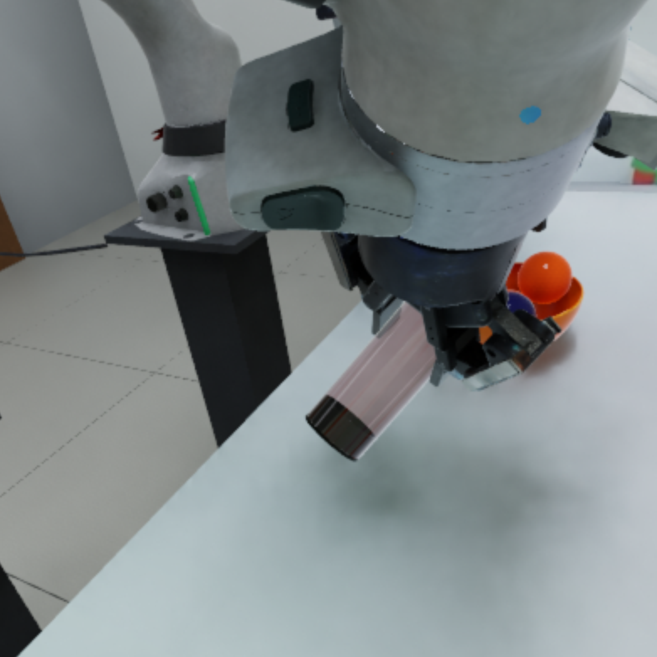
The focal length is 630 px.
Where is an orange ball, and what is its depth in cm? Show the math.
Pixel: (541, 283)
Edge pixels: (521, 265), (567, 288)
Size in the image = √((567 − 521)² + (288 − 265)²) = 51 px
Actual size ≈ 4.1 cm
Distance from the camera = focal length × actual size ÷ size in the image = 630 × 4.1 ÷ 51 = 50.6 cm
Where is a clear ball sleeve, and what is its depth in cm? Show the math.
Pixel: (395, 378)
Edge pixels: (354, 361), (406, 406)
Size in the image = √((406 − 354)² + (406 − 361)²) = 69 px
Actual size ≈ 4.4 cm
Distance from the camera = focal length × actual size ÷ size in the image = 630 × 4.4 ÷ 69 = 40.2 cm
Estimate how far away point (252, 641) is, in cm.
34.3
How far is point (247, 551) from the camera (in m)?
0.396
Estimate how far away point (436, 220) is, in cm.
21.8
